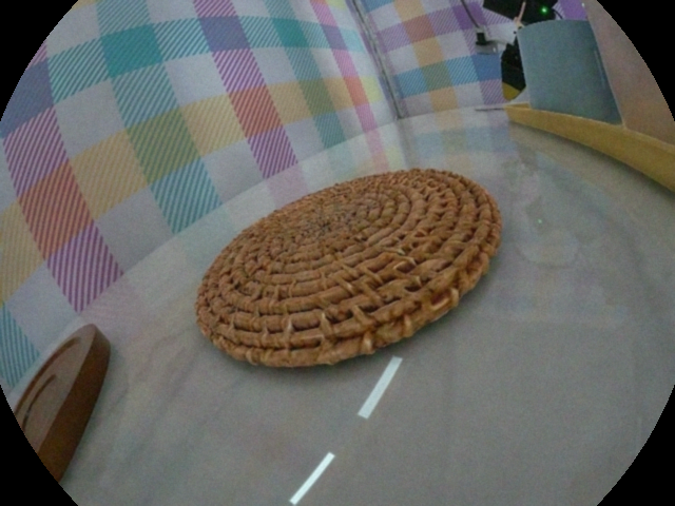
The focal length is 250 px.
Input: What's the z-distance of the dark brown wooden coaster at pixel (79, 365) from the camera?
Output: 4.8 cm
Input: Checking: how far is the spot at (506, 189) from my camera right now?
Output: 7.6 cm
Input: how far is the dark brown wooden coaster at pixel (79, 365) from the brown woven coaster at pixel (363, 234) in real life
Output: 11.1 cm
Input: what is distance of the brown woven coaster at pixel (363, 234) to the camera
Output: 6.9 cm
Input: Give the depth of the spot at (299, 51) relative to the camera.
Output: 42.0 cm
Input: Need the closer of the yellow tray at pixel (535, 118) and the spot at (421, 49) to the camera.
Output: the yellow tray at pixel (535, 118)
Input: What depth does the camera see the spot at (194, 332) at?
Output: 6.6 cm
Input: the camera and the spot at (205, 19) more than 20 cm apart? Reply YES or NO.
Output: YES
